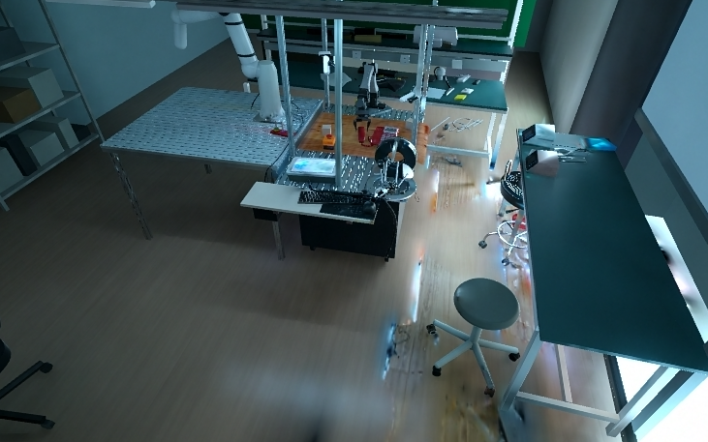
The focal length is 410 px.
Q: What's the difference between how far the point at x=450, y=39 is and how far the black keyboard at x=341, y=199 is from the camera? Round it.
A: 1.3 meters.
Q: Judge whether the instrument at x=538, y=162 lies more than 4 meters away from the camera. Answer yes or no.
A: No.
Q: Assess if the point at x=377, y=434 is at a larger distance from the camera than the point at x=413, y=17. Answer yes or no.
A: Yes.
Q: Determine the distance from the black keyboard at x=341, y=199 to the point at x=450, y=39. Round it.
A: 2.2 meters.
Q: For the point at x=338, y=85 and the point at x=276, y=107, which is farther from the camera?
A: The point at x=276, y=107.
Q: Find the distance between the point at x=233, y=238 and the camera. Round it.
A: 3.2 meters.
